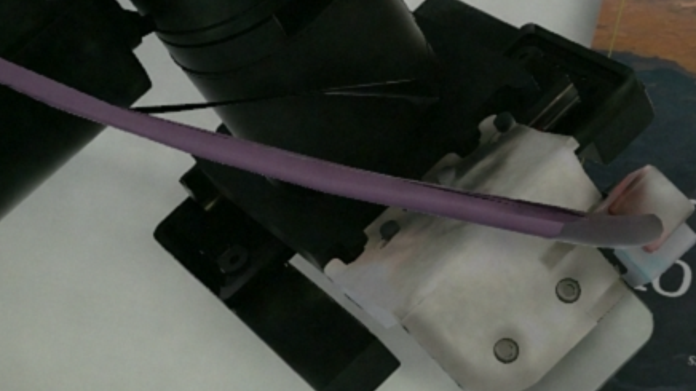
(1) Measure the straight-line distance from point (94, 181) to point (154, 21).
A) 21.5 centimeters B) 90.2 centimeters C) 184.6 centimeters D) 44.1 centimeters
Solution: A
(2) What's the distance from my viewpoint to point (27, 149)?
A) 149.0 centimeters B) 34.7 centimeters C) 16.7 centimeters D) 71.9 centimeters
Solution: B
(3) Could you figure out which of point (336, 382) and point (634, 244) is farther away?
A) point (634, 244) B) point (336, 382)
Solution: B
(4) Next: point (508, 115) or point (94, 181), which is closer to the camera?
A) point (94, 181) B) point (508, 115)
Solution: B
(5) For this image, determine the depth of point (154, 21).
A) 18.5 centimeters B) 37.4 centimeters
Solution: B
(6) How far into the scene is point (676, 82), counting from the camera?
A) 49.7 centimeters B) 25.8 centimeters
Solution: A
